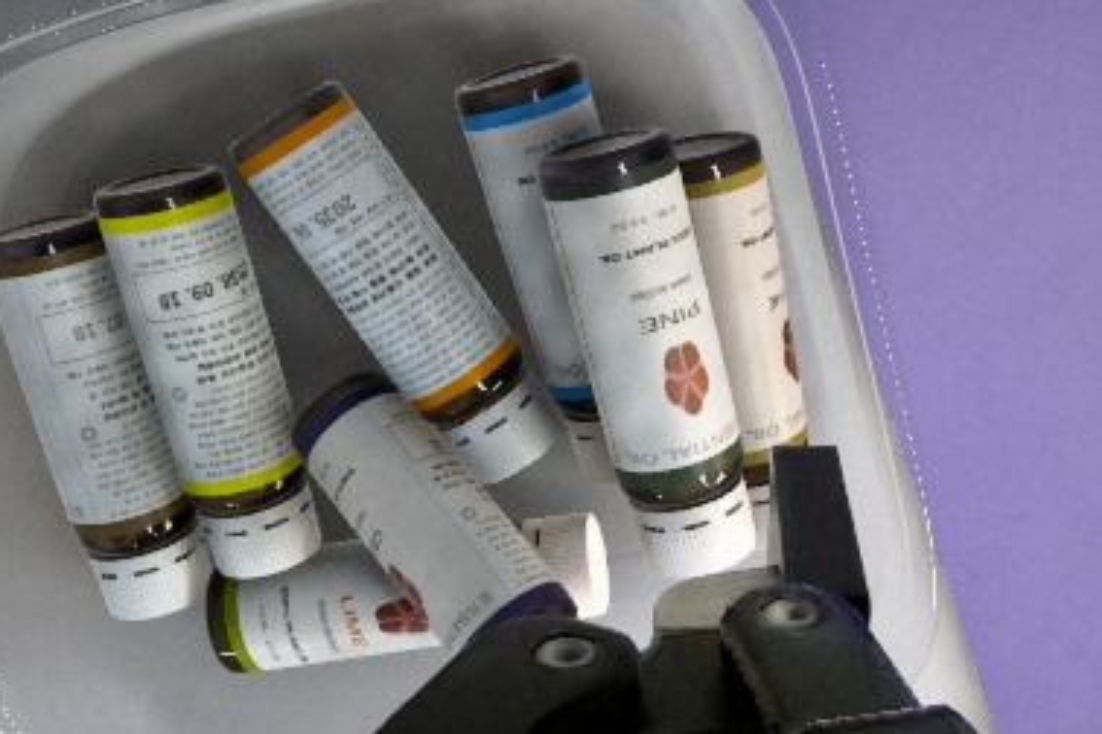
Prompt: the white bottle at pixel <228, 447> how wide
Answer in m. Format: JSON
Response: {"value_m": 0.023}

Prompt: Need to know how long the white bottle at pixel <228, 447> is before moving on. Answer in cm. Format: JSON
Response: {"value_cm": 6.6}

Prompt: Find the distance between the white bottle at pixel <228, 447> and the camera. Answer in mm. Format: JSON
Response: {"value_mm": 285}

